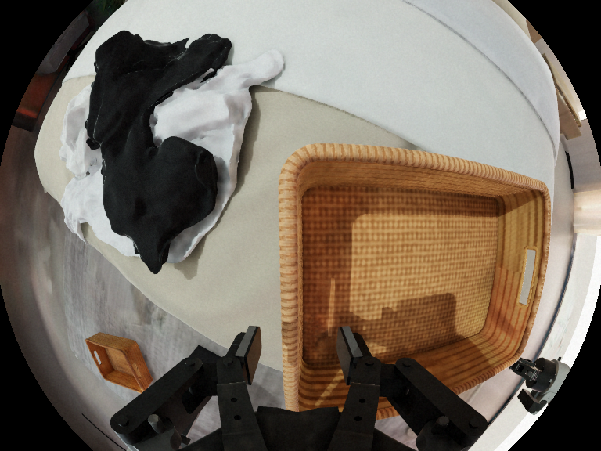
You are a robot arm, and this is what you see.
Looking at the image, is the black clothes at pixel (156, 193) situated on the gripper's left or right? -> Left!
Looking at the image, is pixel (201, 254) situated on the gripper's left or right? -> Left!
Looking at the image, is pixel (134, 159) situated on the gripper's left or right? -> Left!
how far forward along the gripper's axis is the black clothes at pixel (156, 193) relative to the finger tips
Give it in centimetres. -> Approximately 10.2 centimetres.
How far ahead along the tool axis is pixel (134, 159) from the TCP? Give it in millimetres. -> Approximately 99 millimetres.
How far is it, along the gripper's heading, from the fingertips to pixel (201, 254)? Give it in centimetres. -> Close to 16.0 centimetres.
